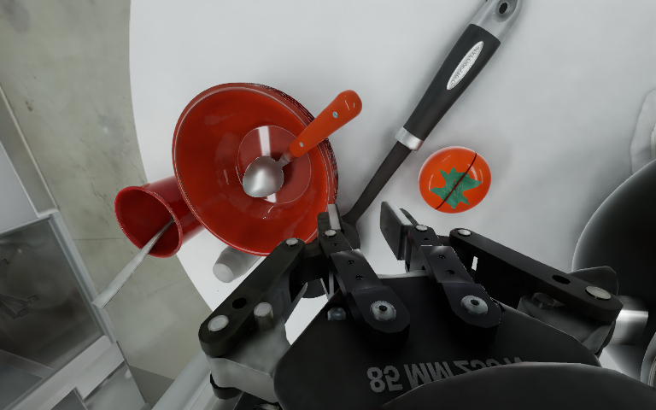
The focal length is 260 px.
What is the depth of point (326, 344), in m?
0.070
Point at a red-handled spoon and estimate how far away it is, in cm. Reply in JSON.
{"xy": [265, 179], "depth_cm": 28.8}
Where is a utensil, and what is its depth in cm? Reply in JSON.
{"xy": [129, 267], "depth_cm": 28.8}
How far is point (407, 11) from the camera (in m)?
0.214
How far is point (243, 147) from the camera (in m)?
0.281
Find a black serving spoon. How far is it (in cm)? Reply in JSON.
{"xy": [453, 67], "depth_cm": 19.9}
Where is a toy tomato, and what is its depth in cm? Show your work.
Location: (477, 186)
Edges: (452, 213), (487, 164)
Size in pixels = √((487 - 452)² + (213 - 164)²) = 60 px
Real size ≈ 4.9 cm
Depth = focal length · real size / size in pixels = 260 · 4.9 / 60 = 21.2 cm
